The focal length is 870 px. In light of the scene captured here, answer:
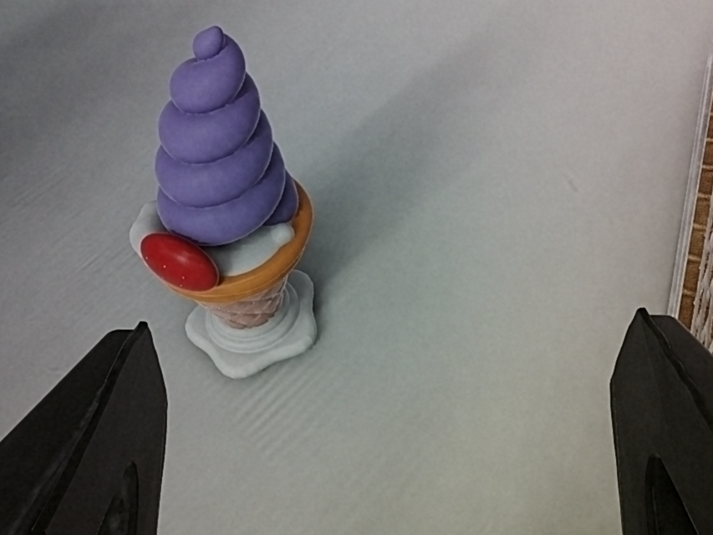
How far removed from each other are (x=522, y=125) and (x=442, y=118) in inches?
1.18

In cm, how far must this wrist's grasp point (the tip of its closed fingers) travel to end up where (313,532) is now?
14.4

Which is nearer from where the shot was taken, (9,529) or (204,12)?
(9,529)

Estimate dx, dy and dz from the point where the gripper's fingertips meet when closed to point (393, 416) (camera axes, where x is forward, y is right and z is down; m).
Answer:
(0.150, 0.007, 0.032)

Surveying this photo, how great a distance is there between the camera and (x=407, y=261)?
286 mm

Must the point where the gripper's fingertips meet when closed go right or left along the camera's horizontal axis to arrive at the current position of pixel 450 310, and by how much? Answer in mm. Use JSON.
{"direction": "right", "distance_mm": 25}

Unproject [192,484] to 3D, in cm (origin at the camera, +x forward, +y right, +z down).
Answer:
(24.5, -4.6, 6.0)

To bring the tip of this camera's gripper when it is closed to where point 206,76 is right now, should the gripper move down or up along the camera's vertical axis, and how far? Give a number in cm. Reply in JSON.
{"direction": "up", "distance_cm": 5.4}

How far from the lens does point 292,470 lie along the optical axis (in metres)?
0.244

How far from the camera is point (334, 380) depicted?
0.261 meters

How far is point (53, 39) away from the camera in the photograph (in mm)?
390

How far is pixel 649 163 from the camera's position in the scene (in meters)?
0.302

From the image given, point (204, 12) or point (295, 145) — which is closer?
point (295, 145)

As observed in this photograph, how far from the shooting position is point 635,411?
94 mm

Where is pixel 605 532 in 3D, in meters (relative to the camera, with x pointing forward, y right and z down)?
(0.222, 0.064, 0.068)

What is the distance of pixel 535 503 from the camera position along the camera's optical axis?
229 millimetres

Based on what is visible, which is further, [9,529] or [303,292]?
[303,292]

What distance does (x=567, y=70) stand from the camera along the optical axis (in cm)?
33.8

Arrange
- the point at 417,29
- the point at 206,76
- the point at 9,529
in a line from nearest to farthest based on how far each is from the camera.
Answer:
the point at 9,529, the point at 206,76, the point at 417,29

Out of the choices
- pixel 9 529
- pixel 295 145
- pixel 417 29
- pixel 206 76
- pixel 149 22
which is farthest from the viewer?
pixel 149 22

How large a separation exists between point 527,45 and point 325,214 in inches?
4.57

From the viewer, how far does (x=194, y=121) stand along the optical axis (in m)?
0.205

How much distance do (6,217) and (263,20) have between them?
0.455ft

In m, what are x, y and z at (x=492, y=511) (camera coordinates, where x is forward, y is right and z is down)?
(0.229, 0.036, 0.064)

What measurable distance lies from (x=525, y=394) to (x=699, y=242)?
69mm

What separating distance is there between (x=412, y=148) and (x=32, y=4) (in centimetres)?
20.9

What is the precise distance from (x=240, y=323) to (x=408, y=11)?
18.0 cm
